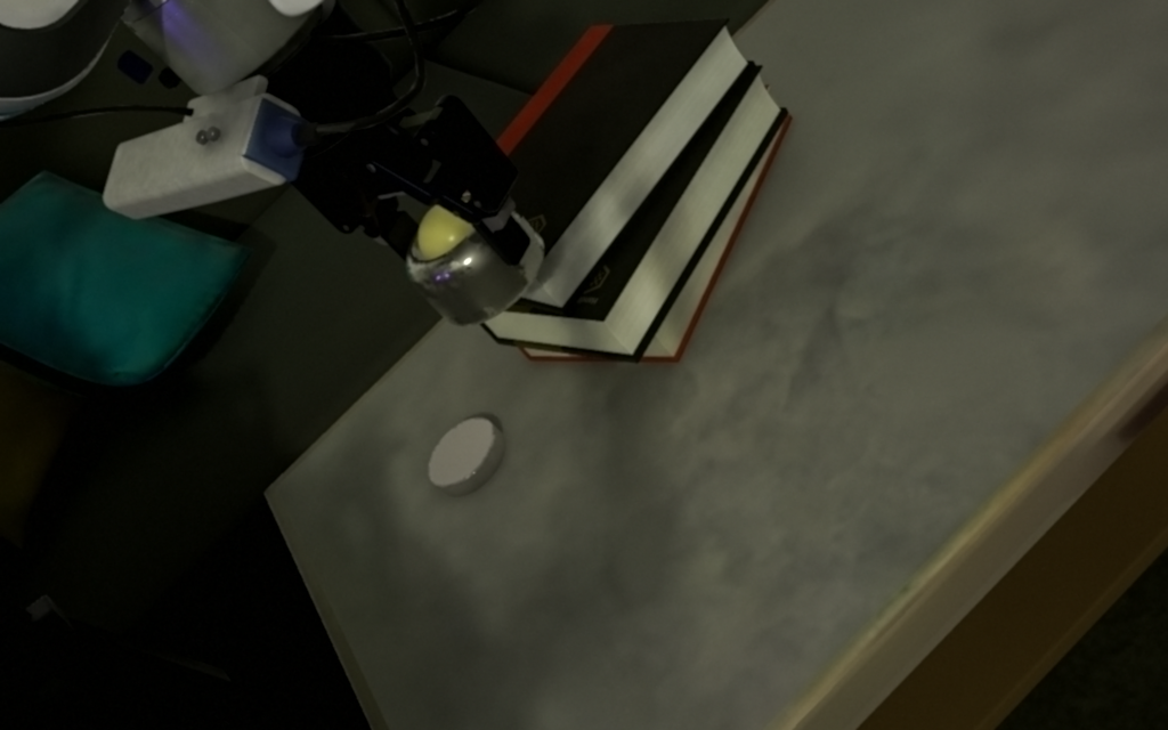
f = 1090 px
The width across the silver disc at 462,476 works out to 6.2 cm.
